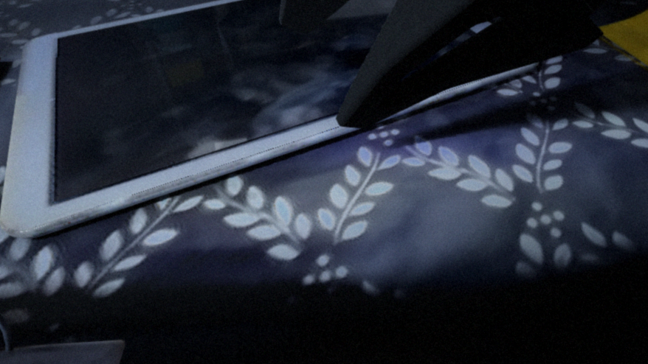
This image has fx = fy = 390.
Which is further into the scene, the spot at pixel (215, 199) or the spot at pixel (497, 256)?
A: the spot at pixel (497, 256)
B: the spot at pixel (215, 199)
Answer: B: the spot at pixel (215, 199)
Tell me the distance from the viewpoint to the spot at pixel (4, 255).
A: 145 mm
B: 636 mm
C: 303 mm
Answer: A: 145 mm
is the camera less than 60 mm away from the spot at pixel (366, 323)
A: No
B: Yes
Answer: A: No
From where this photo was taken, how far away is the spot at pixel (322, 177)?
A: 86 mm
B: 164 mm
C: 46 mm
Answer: B: 164 mm
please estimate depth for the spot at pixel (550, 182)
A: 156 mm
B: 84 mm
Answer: A: 156 mm
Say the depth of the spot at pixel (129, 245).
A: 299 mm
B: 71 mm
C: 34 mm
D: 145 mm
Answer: D: 145 mm
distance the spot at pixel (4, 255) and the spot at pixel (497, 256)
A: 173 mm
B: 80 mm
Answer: A: 173 mm
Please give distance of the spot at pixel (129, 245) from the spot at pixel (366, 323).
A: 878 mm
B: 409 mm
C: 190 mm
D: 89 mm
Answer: D: 89 mm
